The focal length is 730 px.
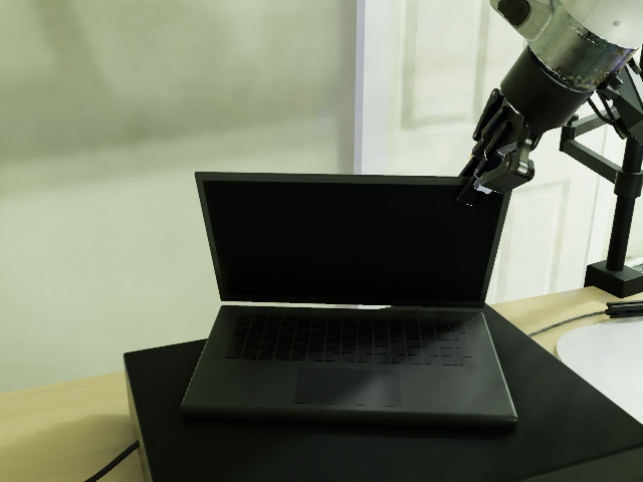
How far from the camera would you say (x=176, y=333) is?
5.797 ft

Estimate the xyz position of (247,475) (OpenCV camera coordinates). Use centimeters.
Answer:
(-6.7, 21.4, 66.1)

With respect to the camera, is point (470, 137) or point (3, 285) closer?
point (3, 285)

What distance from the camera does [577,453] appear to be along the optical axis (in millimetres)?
692

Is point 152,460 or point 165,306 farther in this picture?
point 165,306

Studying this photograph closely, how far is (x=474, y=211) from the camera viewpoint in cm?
79.7

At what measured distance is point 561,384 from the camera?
803 mm

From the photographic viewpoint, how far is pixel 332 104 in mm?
1765

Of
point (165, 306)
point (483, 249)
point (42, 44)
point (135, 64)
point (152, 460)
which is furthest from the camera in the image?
point (165, 306)

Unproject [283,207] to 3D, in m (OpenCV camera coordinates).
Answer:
(-0.042, -0.037, 0.808)

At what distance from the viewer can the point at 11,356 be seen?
1.584 meters

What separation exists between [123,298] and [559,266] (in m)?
1.271

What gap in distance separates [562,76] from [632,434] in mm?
360

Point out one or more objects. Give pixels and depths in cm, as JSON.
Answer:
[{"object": "laptop", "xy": [373, 215], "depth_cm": 81.0}]

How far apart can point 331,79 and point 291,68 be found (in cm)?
11.0

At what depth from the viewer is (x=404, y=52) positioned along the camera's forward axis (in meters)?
1.670

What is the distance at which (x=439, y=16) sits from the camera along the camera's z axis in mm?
1672

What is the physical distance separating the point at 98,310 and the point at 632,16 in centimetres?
134.5
